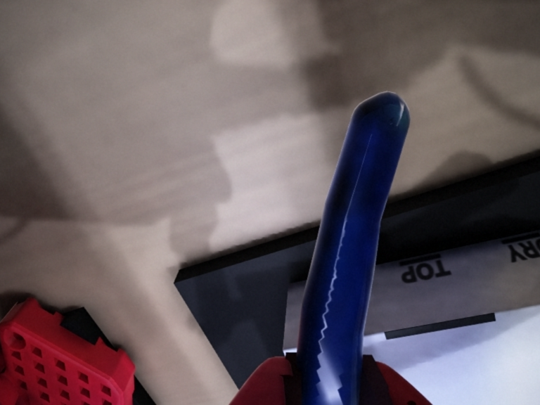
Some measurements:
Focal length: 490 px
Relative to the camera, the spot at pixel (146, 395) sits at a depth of 22.7cm.
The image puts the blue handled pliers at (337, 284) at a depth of 9.0cm.
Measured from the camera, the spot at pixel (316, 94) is 15.5cm away.
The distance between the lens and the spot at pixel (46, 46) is 15.5cm.
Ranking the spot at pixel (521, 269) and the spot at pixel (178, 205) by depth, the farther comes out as the spot at pixel (178, 205).
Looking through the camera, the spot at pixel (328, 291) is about 9.1cm away.
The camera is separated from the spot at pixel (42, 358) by 19.6cm.
